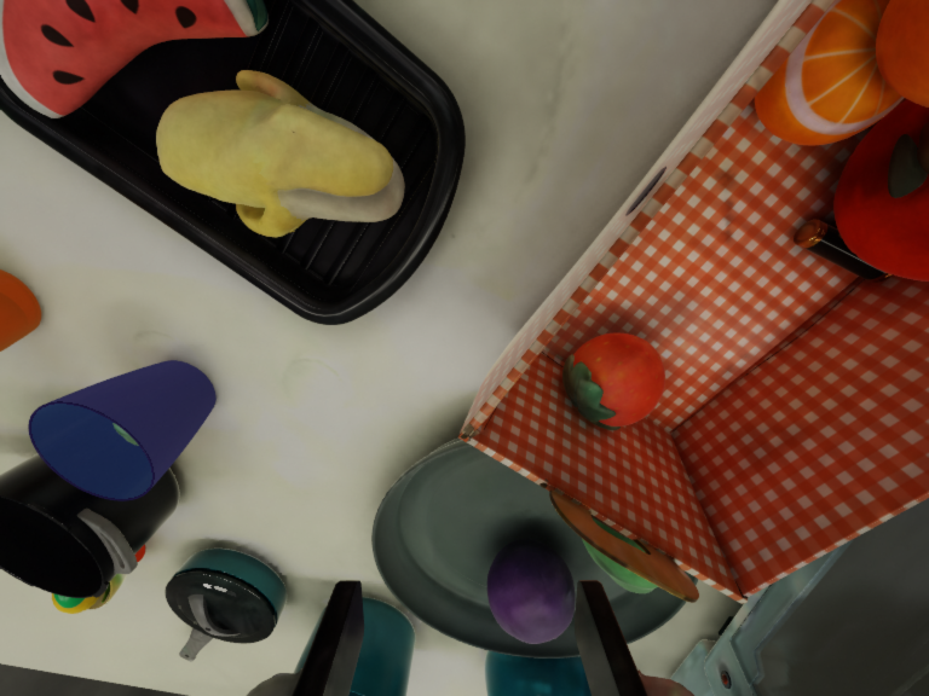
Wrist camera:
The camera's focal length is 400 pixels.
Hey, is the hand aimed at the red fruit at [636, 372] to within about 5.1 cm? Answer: No.
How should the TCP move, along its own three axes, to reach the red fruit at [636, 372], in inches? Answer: 3.5 in to the right, 1.7 in up and 3.7 in forward.
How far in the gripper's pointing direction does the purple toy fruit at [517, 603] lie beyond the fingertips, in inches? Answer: Roughly 5.1 in.
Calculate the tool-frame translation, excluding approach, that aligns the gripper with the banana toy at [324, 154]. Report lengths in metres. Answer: 0.060 m to the left and 0.145 m up.
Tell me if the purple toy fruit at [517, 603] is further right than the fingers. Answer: Yes.
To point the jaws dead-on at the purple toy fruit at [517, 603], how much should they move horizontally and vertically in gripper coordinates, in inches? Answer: 1.5 in to the right and 5.7 in down.
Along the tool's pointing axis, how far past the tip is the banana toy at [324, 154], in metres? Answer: Roughly 0.075 m.
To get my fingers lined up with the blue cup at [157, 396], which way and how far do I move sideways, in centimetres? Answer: 20.3 cm to the left.
